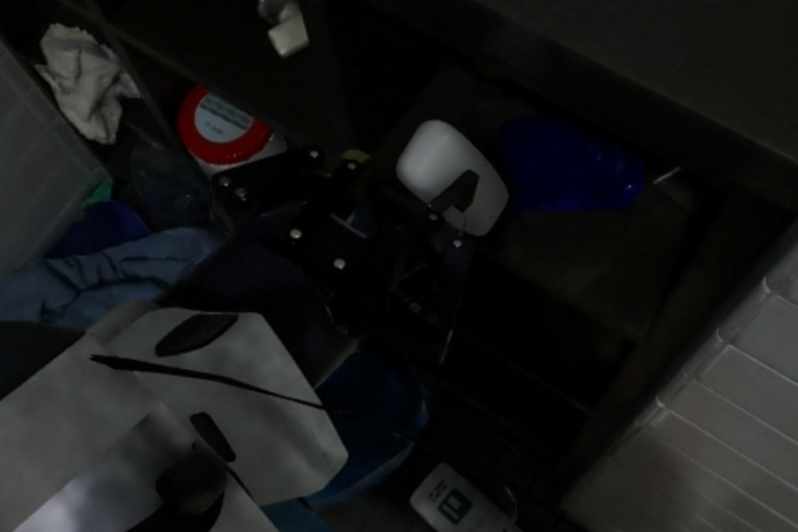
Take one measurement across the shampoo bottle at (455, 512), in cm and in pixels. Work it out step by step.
True size ≈ 7.3 cm
Edges: (437, 531), (479, 489)
Apparent size = √((479 − 437)² + (531 − 489)²) = 59 px
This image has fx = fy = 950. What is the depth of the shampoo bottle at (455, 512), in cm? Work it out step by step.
Depth = focal length × true size / apparent size = 950 × 7.3 / 59 = 117.5 cm
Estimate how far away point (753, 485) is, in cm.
61.9
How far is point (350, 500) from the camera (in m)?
1.226
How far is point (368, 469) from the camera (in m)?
1.111
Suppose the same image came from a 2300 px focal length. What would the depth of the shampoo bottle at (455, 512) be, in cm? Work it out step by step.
Depth = focal length × true size / apparent size = 2300 × 7.3 / 59 = 284.6 cm
